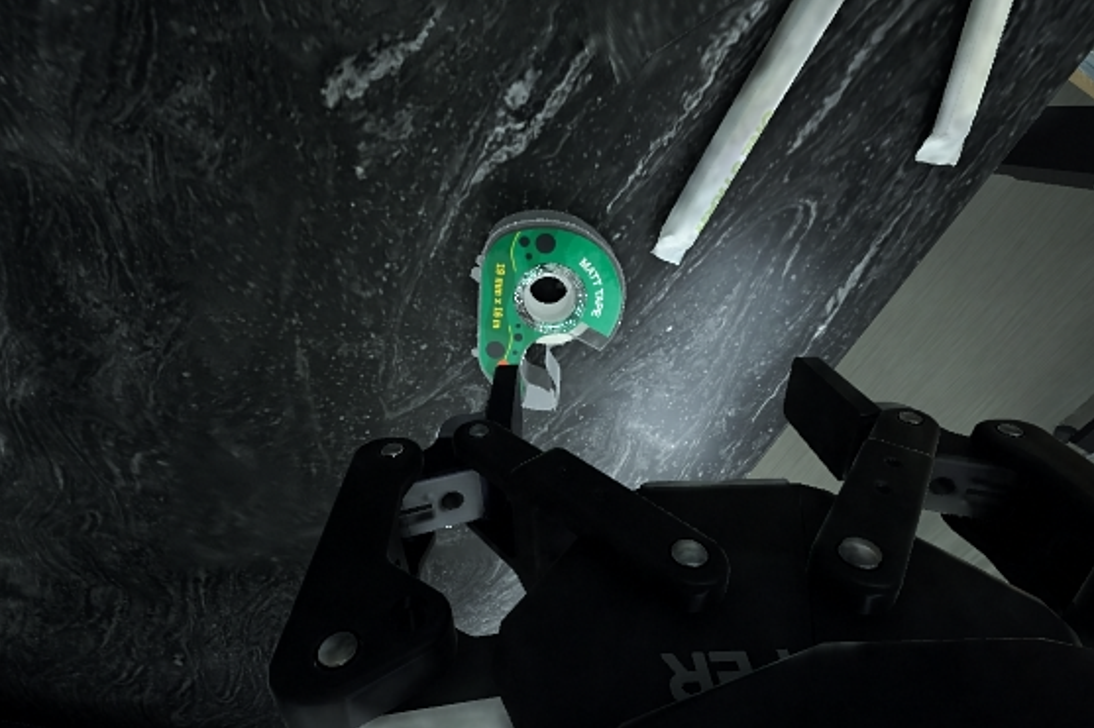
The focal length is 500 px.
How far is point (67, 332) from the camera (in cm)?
26.5
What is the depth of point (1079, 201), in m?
1.086
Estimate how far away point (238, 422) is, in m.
0.296
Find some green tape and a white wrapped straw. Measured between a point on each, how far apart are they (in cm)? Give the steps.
Green tape: pixel (576, 265), depth ≈ 23.0 cm
White wrapped straw: pixel (721, 154), depth ≈ 21.7 cm
Difference in the image plane ≈ 7.7 cm
Depth difference = 23.0 − 21.7 = 1.3 cm
Straight-line distance = √(difference in the image plane² + depth difference²) = √(7.7² + 1.3²) = 7.8 cm
